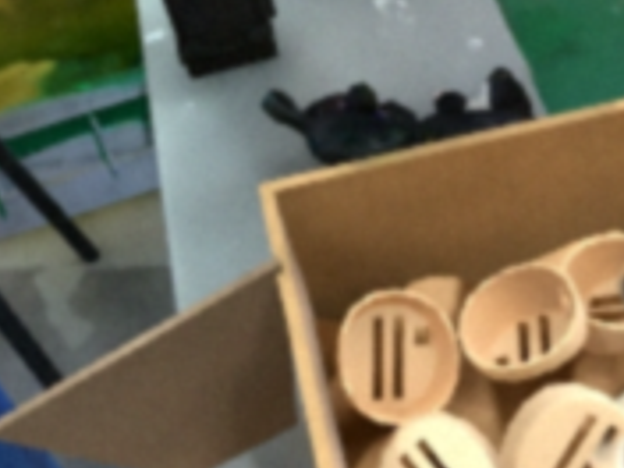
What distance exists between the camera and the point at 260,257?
0.692m

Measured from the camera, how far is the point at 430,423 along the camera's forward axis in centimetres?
50.6

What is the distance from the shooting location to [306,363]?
47.9cm

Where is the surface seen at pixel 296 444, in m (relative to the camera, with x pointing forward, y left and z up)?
(0.613, 0.008, -0.106)

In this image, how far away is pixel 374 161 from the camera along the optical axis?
0.539 m

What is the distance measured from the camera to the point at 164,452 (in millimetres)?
561

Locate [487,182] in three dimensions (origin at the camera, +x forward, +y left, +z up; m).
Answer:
(0.557, -0.082, 0.024)

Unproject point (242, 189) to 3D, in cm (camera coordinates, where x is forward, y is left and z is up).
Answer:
(72.7, 4.2, 2.7)

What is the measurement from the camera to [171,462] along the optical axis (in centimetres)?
56.7

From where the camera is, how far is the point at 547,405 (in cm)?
47.9

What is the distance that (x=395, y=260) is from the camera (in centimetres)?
59.2

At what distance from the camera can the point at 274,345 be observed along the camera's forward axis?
541 mm
